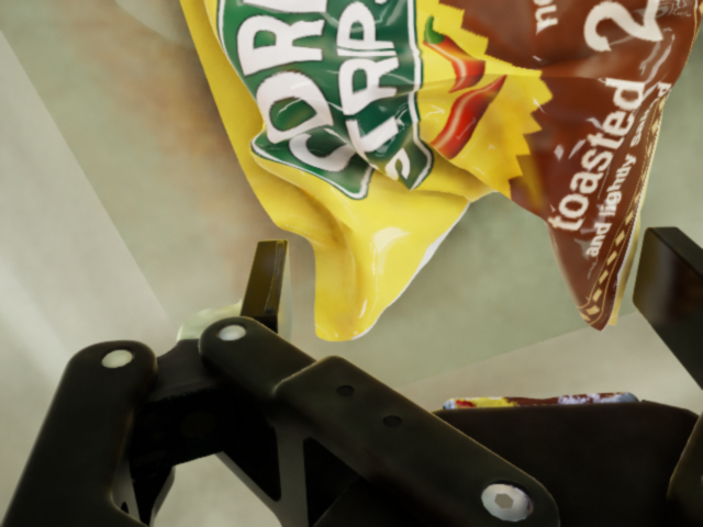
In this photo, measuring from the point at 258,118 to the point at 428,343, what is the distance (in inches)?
3.90

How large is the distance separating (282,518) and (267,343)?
0.028 meters

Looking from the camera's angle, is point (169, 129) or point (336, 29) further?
point (169, 129)

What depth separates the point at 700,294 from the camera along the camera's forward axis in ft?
0.442

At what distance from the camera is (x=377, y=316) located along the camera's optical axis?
15.7 cm

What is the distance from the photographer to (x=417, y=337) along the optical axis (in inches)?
8.70

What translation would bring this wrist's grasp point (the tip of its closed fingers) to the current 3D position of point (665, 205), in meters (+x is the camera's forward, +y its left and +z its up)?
(0.030, -0.068, 0.013)

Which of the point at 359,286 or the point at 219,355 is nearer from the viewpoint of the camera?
the point at 219,355

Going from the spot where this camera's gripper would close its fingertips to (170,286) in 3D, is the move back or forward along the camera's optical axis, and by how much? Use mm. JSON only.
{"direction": "forward", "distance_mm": 36}

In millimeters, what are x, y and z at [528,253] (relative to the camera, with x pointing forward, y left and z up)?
(208, -55, 3)

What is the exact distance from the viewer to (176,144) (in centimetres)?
19.0

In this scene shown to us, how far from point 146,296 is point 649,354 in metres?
0.165

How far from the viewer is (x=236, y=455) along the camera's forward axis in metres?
0.117

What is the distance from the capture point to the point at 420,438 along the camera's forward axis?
8.4 cm

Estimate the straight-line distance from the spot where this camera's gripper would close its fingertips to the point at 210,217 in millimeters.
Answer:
75

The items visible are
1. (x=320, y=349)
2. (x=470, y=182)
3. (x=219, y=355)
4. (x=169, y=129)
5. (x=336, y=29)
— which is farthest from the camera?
(x=320, y=349)

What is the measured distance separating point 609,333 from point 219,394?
154 millimetres

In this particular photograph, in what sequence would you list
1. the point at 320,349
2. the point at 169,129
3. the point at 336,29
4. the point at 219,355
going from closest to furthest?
the point at 219,355, the point at 336,29, the point at 169,129, the point at 320,349

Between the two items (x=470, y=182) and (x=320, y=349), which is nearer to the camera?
(x=470, y=182)

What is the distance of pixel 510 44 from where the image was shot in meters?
0.132

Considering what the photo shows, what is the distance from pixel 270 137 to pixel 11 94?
90mm

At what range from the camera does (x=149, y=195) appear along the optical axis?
7.70 inches

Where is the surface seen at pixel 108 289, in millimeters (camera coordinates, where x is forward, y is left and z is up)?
(206, 75, -8)

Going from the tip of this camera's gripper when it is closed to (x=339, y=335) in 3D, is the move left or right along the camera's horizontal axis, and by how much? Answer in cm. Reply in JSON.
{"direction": "left", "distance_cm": 3.0}

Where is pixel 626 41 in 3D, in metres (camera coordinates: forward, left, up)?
(0.125, -0.052, 0.042)

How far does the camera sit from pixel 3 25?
0.567 ft

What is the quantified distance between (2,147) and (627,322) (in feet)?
0.648
